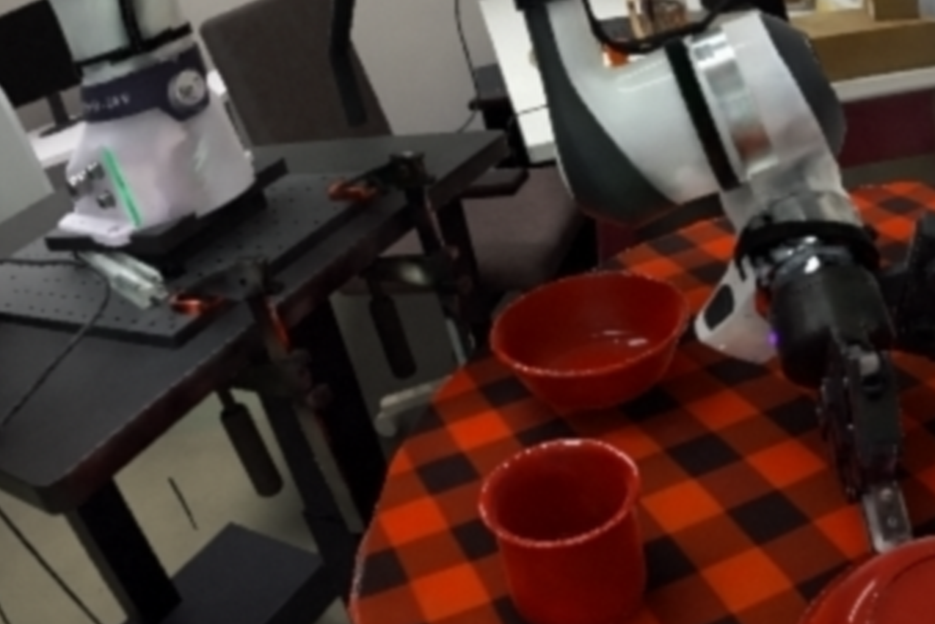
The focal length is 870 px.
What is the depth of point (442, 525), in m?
0.60
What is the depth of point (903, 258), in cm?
75.8
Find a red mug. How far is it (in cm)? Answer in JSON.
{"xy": [572, 528], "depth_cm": 54.7}
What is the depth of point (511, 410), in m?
0.70
